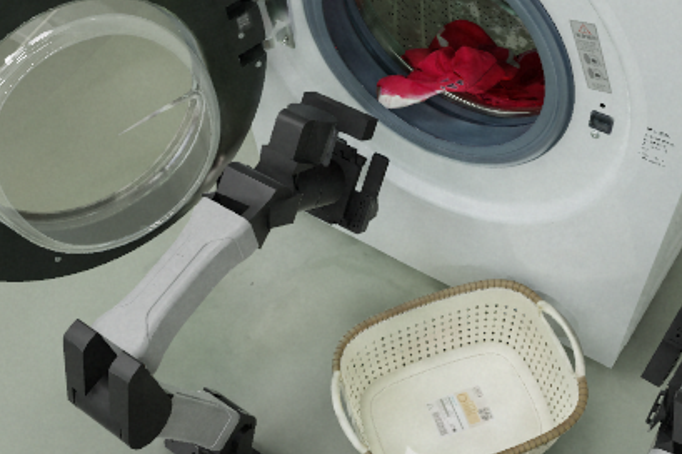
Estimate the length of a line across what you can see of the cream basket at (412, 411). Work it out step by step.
Real span ≈ 31.9 cm
Edges: (341, 425), (581, 345)
Span in pixels = sqrt((581 - 341)^2 + (425 - 345)^2) = 253 px
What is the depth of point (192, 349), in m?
1.317
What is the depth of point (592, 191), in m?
0.924
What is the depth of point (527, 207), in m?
1.031
